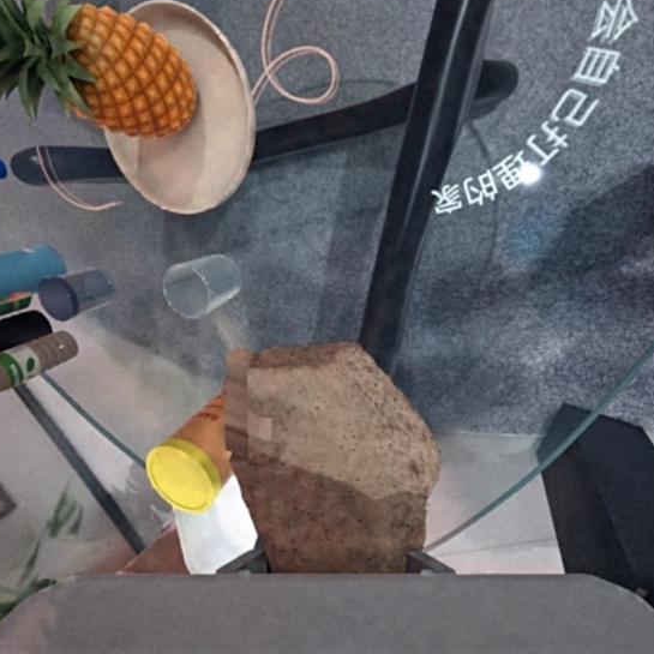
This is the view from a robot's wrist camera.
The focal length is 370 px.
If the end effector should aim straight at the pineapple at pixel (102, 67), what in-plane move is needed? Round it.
Left by 0.18 metres, then up by 0.32 metres.
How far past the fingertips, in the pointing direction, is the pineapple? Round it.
0.09 metres.
